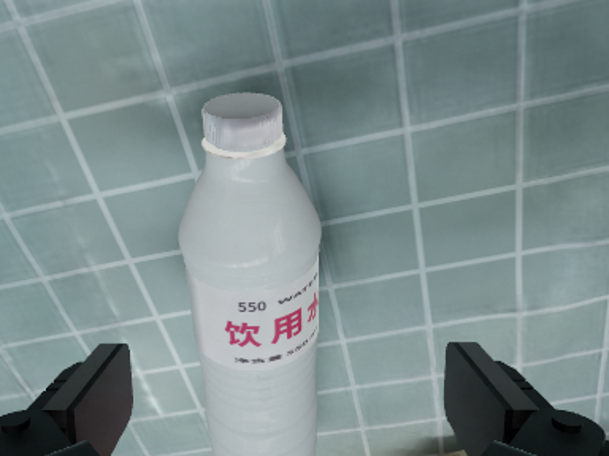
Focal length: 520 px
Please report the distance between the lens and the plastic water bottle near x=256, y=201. 19.0 cm
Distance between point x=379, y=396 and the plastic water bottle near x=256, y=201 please 18.5 cm
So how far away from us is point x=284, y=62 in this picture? 21.3 cm
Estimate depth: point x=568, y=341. 30.1 cm
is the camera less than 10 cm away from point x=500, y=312 Nope
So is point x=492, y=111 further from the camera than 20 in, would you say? Nope
